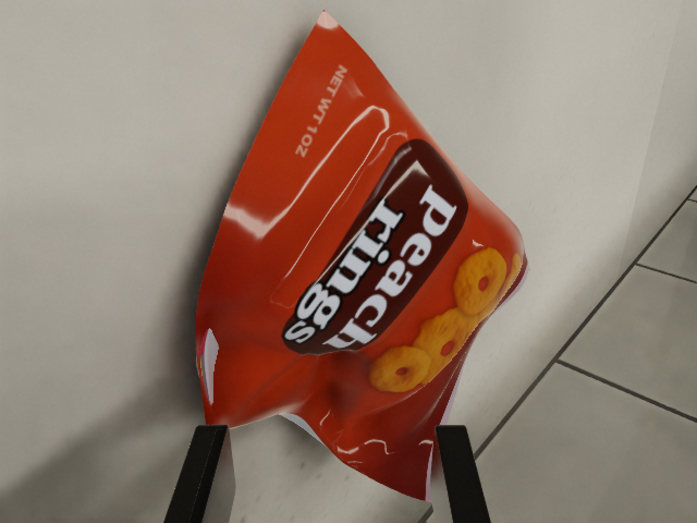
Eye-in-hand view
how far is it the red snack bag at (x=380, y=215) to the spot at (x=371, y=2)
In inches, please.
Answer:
3 in
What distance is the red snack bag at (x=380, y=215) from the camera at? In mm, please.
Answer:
168 mm
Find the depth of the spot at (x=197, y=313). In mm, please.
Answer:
151 mm
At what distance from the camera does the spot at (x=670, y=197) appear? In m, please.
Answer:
0.68 m
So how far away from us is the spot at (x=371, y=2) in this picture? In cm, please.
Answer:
19 cm
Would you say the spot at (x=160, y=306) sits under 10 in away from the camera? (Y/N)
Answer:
Y
